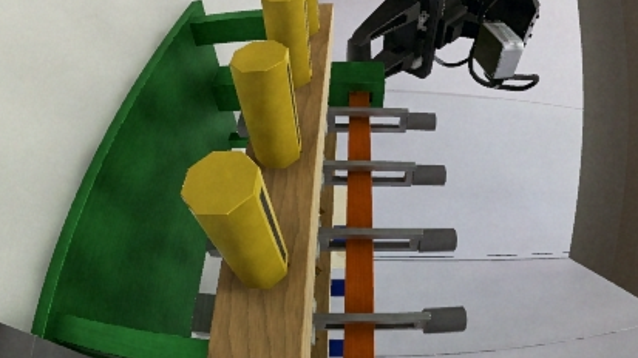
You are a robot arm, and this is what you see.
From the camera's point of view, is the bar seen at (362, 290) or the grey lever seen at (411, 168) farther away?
grey lever
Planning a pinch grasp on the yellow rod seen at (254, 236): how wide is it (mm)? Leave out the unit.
16
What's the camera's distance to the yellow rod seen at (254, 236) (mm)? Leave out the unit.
76
